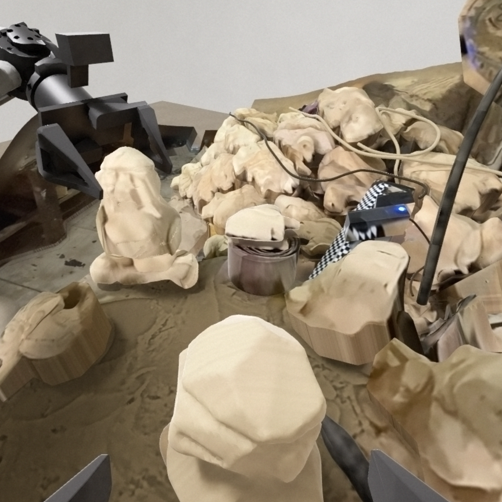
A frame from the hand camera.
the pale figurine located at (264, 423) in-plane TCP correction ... Right 1.0cm, then up 0.8cm.
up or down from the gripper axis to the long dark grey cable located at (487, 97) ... Up.
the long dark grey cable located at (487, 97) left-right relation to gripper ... Right.
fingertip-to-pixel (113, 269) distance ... 33.7cm.
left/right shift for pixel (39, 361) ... Left 17.3cm.
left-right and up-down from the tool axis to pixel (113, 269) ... Left 15.3cm, then down 1.6cm.
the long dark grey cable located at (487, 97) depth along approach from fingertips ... 15.2cm.
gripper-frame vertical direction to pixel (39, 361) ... Down.
